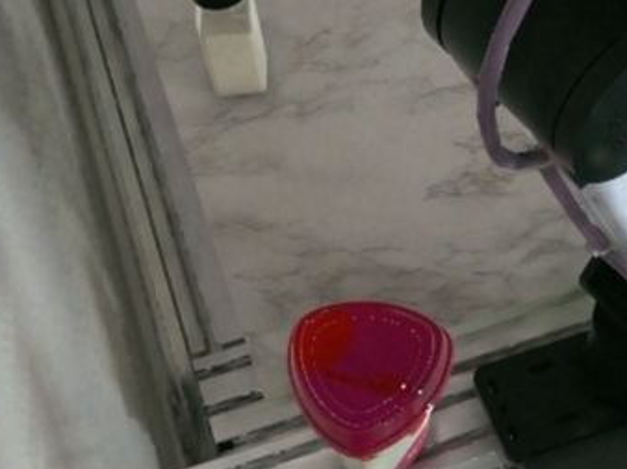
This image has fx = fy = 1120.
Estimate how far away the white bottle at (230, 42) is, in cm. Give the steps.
Physical size ~ 4.5 cm
Edge pixels: (204, 49), (261, 36)
Size in the image = sqrt((261 - 204)**2 + (49 - 36)**2) = 58 px
Depth = focal length * physical size / size in the image = 1120 * 4.5 / 58 = 86.9 cm
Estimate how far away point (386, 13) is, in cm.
94.1
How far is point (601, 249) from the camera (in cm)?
54.8
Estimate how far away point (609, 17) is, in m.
0.37
